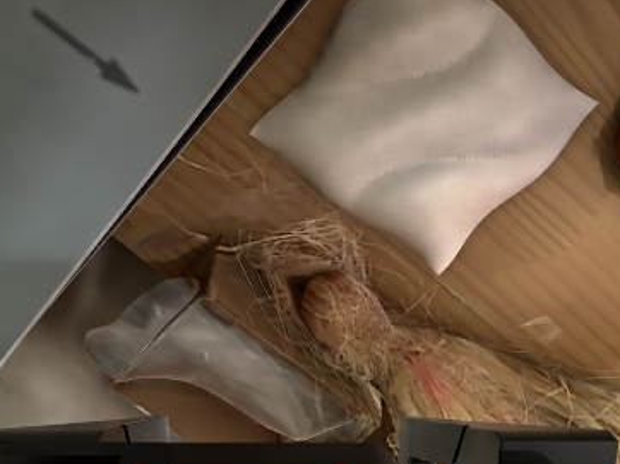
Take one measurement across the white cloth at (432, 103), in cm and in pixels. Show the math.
Physical span ≈ 13.5 cm
Endpoints: (348, 215), (503, 11)
Apparent span = √((503 − 348)² + (215 − 11)²) = 256 px
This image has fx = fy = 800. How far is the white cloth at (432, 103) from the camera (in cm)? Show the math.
Distance = focal length × physical span / apparent span = 800 × 13.5 / 256 = 42.2 cm
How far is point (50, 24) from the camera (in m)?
0.235
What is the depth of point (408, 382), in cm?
48.6
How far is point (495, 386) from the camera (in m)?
0.493
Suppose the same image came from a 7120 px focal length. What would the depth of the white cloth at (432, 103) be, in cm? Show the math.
Distance = focal length × physical span / apparent span = 7120 × 13.5 / 256 = 375.5 cm
